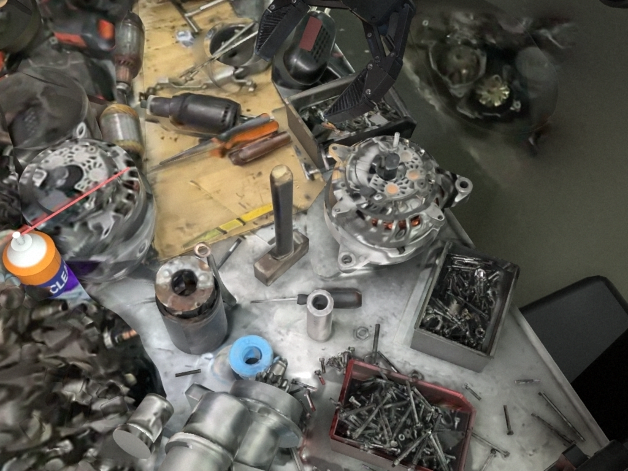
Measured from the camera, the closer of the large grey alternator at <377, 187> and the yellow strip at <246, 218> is the large grey alternator.
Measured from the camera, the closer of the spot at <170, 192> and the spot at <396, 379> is the spot at <396, 379>.
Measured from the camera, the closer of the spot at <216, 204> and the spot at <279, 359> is the spot at <279, 359>.
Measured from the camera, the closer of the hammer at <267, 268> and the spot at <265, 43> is the spot at <265, 43>.
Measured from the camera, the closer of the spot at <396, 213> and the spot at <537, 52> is the spot at <396, 213>.
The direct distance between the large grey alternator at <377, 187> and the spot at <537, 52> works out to 154.3 centimetres.
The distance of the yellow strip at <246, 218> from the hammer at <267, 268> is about 10.1 centimetres.
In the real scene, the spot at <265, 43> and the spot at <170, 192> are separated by 35.7 centimetres, point to point.
